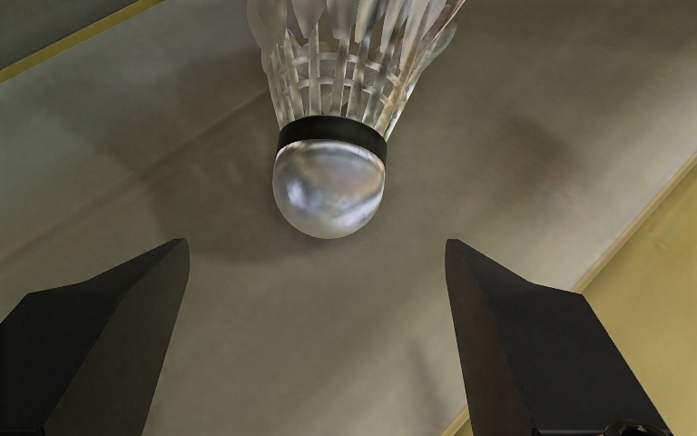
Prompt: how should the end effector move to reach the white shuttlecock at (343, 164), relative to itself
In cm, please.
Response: 0.4 centimeters right, 0.3 centimeters up and 4.1 centimeters forward.

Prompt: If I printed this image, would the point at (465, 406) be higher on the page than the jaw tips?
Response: No.

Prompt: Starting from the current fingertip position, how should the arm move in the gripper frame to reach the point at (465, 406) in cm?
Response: 3.1 centimeters right, 4.2 centimeters down and 1.3 centimeters forward to get there.

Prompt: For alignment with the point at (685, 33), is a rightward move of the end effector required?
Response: yes

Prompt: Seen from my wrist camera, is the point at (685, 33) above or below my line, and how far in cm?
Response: About 2.1 centimeters up.

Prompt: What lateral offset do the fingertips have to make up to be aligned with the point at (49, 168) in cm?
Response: From here, 7.7 centimeters left.

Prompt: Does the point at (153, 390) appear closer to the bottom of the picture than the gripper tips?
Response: Yes.

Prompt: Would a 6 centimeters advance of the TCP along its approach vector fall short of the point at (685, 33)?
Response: yes

